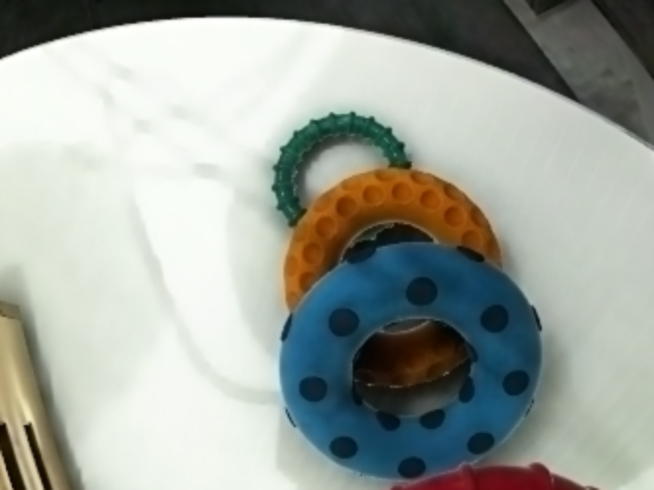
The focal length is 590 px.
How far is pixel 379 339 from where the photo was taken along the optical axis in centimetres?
22.6

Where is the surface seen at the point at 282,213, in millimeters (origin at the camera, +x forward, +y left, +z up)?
(270, 20, 14)

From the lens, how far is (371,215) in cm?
22.9

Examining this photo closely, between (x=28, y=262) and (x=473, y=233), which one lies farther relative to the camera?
(x=28, y=262)

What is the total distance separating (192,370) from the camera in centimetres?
25.9

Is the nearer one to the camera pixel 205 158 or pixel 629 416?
pixel 629 416

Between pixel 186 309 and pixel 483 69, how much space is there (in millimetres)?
182

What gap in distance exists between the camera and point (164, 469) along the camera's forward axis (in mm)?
250

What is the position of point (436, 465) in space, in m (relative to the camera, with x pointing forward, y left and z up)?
(0.209, -0.040, -0.083)

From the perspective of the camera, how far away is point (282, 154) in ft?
0.870

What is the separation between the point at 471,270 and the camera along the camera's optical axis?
0.192 m

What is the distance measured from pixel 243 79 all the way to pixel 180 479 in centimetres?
19.6

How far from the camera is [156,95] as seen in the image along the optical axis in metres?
0.297

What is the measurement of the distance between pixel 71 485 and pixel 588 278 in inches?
10.13

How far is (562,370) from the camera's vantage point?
0.765 ft

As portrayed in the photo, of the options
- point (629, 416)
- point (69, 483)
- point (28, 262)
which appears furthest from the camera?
point (28, 262)

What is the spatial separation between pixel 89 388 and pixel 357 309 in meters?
0.151
